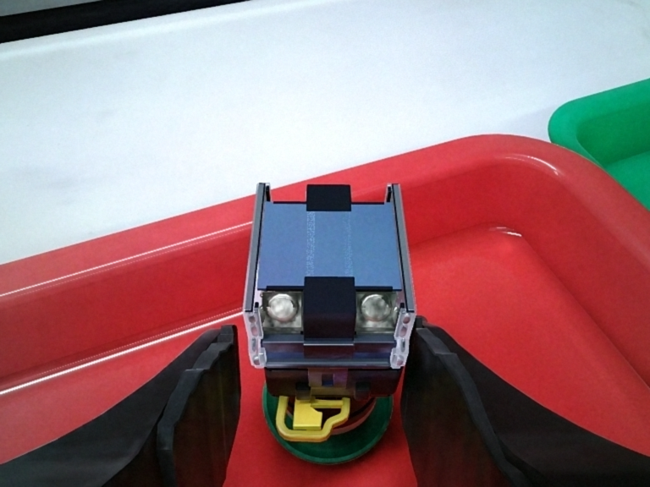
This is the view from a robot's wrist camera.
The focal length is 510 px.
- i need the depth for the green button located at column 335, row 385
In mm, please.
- 105 millimeters
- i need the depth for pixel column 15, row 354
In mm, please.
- 154 millimeters
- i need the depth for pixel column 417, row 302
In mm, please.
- 178 millimeters
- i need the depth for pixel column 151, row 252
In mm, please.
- 154 millimeters
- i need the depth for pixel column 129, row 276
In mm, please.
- 154 millimeters
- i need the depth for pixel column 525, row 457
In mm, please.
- 61 millimeters
